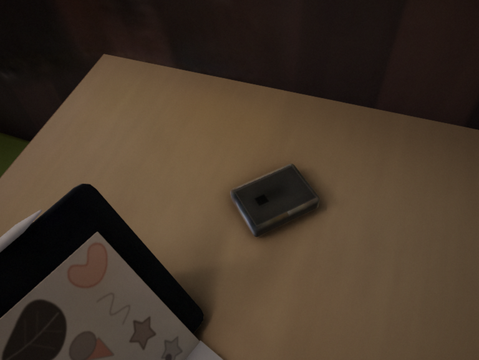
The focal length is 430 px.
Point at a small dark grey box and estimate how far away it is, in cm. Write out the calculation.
Position in the image: (261, 207)
Edges: (240, 215), (307, 182)
Apparent size = √((307 − 240)² + (215 − 182)²) = 75 px
Physical size ≈ 8.7 cm
Depth = focal length × physical size ÷ apparent size = 430 × 8.7 ÷ 75 = 49.9 cm
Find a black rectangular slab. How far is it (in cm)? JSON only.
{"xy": [32, 254], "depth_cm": 32.8}
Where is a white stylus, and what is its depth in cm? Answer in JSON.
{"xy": [9, 236], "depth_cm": 31.5}
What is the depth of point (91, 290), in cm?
35.1
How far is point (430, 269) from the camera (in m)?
0.45
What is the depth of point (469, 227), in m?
0.47
